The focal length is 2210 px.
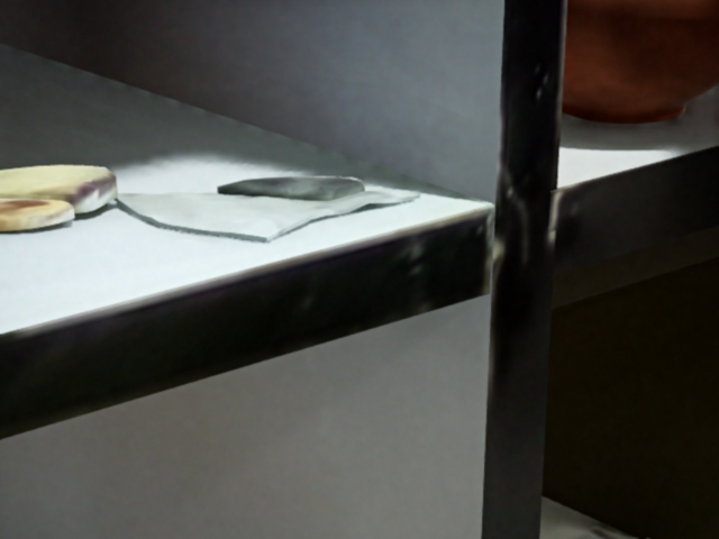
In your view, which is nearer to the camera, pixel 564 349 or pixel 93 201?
pixel 93 201

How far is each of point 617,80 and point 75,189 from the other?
0.586ft

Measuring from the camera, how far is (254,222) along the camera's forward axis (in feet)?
1.915

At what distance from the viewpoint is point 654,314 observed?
1024 mm

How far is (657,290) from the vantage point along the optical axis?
102.1cm

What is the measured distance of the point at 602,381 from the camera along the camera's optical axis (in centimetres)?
101.1

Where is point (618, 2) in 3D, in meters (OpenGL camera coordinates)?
(0.076, 0.078, -0.651)

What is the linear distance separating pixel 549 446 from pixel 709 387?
0.112 m

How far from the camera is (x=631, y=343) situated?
1018mm

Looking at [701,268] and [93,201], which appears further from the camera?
[701,268]

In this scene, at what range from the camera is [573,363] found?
3.258 feet

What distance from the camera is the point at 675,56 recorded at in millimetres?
664

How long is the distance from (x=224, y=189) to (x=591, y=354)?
1.383ft

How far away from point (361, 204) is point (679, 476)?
50.4 cm

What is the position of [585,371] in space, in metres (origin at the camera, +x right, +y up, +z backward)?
(0.102, -0.046, -1.001)

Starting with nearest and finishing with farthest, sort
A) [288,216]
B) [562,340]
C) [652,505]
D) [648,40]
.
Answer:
[288,216], [648,40], [562,340], [652,505]

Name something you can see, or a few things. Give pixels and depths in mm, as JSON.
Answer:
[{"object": "flat pale sheet", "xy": [262, 195], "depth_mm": 604}]

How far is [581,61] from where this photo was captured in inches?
26.39
